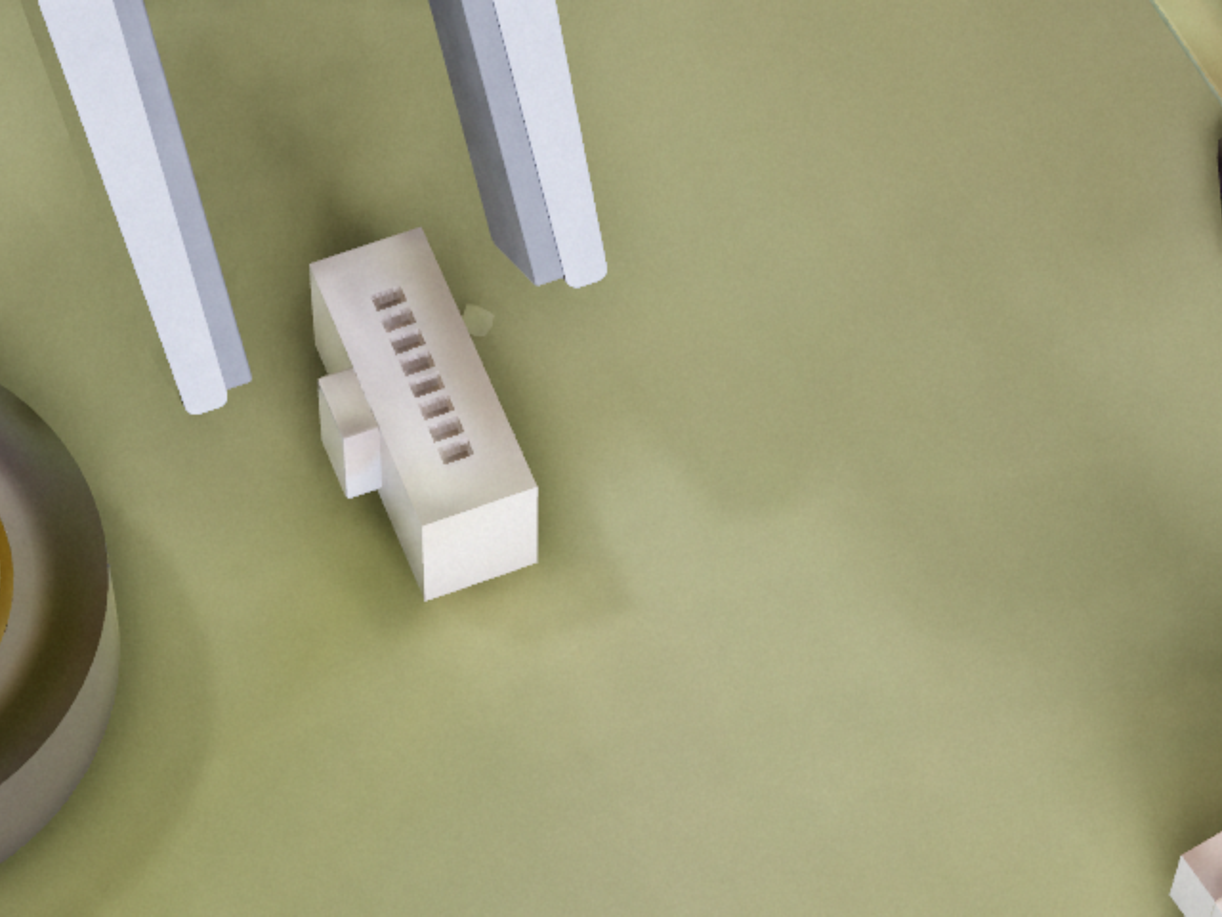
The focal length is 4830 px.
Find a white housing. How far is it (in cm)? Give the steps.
Position in the image: (401, 436)
Edge pixels: (336, 254), (481, 580)
Apparent span = √((481 - 336)² + (580 - 254)²) = 357 px
Actual span ≈ 3.7 cm
Depth = focal length · actual span / apparent span = 4830 · 3.7 / 357 = 50.1 cm
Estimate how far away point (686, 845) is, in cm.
49.4
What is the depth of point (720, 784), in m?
0.497
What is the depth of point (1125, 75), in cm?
53.9
